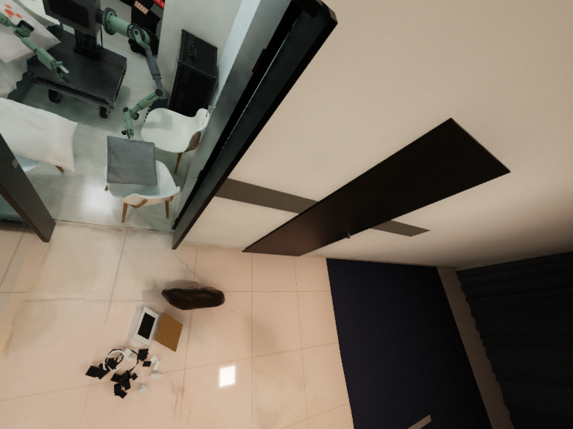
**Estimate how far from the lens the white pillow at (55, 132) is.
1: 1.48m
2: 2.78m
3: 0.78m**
1

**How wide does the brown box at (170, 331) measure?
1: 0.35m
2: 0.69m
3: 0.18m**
3

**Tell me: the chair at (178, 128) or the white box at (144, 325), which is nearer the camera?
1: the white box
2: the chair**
1

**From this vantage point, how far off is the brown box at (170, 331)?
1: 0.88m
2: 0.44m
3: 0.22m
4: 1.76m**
4

